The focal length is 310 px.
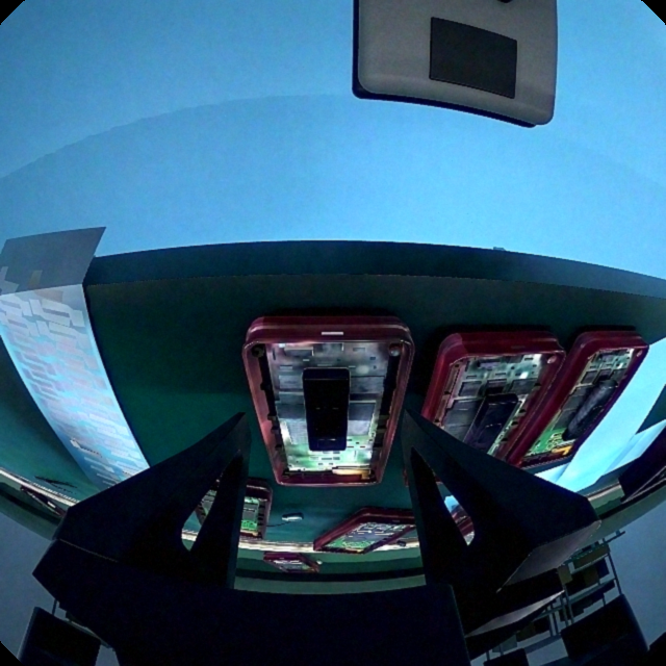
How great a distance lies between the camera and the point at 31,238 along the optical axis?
0.330 ft

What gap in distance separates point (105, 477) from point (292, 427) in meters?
0.211

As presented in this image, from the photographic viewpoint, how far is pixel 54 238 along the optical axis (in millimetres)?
100

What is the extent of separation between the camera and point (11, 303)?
0.097 m

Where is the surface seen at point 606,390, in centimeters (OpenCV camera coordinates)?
(13.8, 2.9, 11.3)

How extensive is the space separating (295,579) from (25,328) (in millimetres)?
609

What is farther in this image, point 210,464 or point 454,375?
point 454,375

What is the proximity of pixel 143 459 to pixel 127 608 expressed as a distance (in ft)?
0.598

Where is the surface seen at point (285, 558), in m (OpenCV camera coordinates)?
(-0.065, 0.308, 0.348)

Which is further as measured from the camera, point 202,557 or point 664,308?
point 664,308

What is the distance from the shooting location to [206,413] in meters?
0.143

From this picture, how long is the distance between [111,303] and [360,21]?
699 millimetres

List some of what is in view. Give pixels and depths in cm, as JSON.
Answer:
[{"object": "red framed circuit board", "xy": [365, 539], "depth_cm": 23.9}, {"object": "sticker sheet", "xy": [40, 269], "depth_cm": 9.7}, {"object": "black rectangular block", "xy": [586, 413], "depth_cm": 12.4}]

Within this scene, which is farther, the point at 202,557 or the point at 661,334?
the point at 661,334

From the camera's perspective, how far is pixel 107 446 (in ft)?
0.547

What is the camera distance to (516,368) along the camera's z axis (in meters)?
0.113

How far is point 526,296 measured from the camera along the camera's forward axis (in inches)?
4.15

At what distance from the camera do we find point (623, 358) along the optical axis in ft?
0.374
